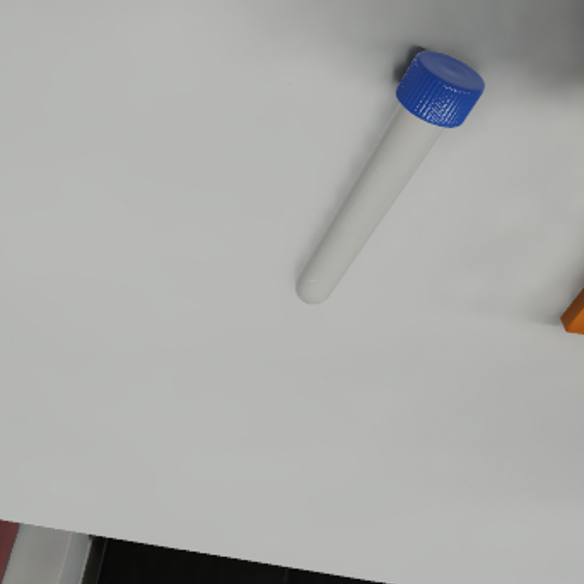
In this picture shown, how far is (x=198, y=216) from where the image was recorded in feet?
0.730

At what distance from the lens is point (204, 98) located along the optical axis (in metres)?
0.191

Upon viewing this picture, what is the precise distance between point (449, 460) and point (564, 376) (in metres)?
0.083

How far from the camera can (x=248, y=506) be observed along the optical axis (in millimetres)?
386

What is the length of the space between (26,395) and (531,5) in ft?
0.934

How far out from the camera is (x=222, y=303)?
255 millimetres

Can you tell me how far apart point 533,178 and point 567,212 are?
0.021 m

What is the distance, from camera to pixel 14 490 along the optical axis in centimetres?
38.5

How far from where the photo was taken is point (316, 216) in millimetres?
224

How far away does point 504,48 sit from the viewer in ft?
0.607

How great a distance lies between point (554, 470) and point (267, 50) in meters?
0.278

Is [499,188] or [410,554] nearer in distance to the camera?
[499,188]

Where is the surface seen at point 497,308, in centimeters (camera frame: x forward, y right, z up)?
(25.7, 8.1, -0.8)

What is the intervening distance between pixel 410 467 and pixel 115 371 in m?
0.178

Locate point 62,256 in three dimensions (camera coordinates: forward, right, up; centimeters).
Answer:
(23.6, -10.0, 1.5)

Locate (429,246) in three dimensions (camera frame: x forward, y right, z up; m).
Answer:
(0.235, 0.050, 0.017)

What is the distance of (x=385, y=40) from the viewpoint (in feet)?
0.595

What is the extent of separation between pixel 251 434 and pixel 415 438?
3.46 inches

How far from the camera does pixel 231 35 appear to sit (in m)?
0.178
